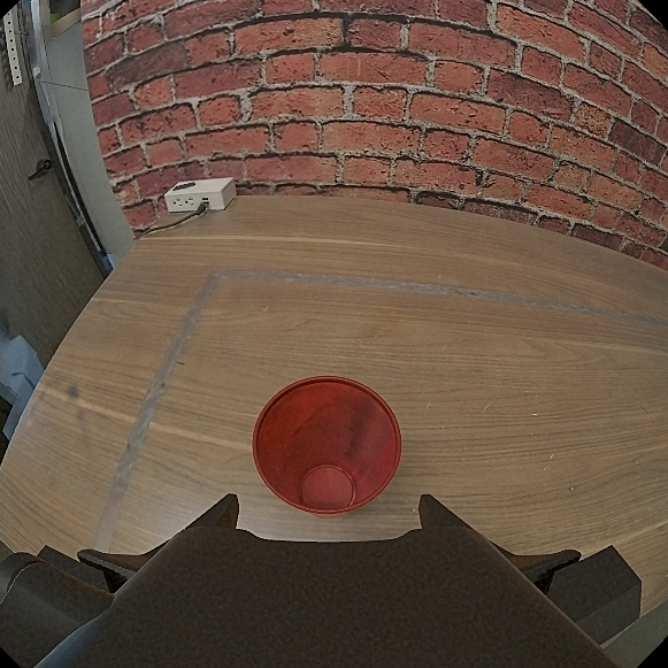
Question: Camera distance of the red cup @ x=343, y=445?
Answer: Around 9.1 inches.

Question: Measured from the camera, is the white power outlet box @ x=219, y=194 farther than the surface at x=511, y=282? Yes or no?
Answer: Yes.

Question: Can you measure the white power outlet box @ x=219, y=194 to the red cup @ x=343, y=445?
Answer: Around 20.7 inches.

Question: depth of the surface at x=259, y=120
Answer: Around 19.3 inches.

